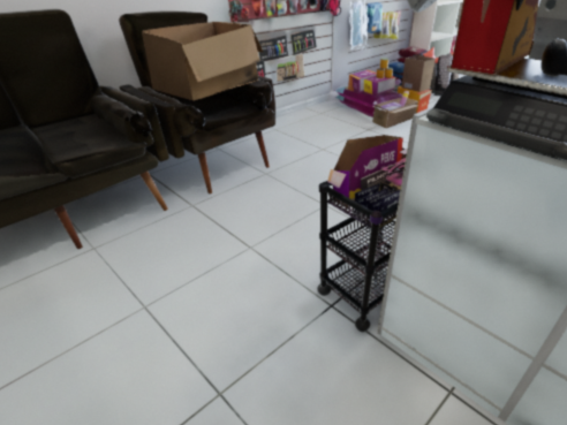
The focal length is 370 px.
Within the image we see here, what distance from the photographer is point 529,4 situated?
2.654 ft

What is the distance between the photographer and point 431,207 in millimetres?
999

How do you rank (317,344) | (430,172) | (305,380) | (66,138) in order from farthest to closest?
(66,138) > (317,344) > (305,380) > (430,172)

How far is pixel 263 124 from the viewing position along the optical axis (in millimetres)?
2477

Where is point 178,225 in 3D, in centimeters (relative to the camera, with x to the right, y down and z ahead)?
(-57.6, 8.3, 213.3)

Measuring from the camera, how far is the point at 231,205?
7.472 ft

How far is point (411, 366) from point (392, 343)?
4.61 inches

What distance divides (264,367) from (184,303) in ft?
1.63

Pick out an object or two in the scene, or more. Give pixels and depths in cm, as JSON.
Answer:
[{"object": "black barcode scanner", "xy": [552, 61], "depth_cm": 76.0}, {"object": "cardboard display box", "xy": [488, 22], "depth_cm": 77.7}, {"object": "black wheeled basket trolley", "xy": [372, 253], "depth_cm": 121.1}, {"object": "large open cardboard box", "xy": [183, 52], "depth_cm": 197.7}]

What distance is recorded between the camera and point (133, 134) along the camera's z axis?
1.96m

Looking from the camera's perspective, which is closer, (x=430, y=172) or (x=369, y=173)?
(x=430, y=172)

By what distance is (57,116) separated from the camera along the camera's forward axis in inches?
83.67

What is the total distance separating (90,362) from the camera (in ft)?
4.64

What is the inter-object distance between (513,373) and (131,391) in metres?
1.25

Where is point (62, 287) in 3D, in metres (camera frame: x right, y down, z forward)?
(-0.993, 0.353, 1.765)

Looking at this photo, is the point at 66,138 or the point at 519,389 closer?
the point at 519,389

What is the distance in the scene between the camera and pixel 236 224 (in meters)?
2.11

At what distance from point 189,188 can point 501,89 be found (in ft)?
6.54
